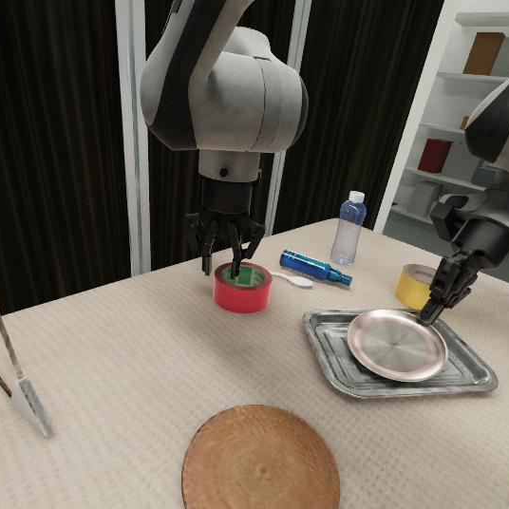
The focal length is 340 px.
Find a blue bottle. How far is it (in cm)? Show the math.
Location: (321, 273)
Opposite edges: (280, 256), (327, 273)
Apparent size = sqrt((327 - 280)^2 + (273 - 256)^2) = 50 px
True size ≈ 10.6 cm
Distance = focal length * true size / apparent size = 340 * 10.6 / 50 = 72.1 cm
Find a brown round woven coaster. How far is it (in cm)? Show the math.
Location: (243, 470)
Opposite edges: (181, 475), (339, 475)
Apparent size = 339 - 181 = 158 px
True size ≈ 15.5 cm
Distance = focal length * true size / apparent size = 340 * 15.5 / 158 = 33.4 cm
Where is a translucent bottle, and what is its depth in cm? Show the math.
Location: (339, 250)
Opposite edges: (341, 264), (355, 202)
Apparent size = sqrt((355 - 341)^2 + (264 - 202)^2) = 64 px
True size ≈ 14.3 cm
Distance = focal length * true size / apparent size = 340 * 14.3 / 64 = 76.0 cm
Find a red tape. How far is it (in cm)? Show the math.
Location: (236, 290)
Opposite edges: (213, 285), (270, 289)
Apparent size = sqrt((270 - 213)^2 + (289 - 285)^2) = 57 px
True size ≈ 9.6 cm
Distance = focal length * true size / apparent size = 340 * 9.6 / 57 = 57.3 cm
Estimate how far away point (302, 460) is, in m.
0.347
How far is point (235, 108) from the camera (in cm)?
33.2
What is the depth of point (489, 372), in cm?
48.6
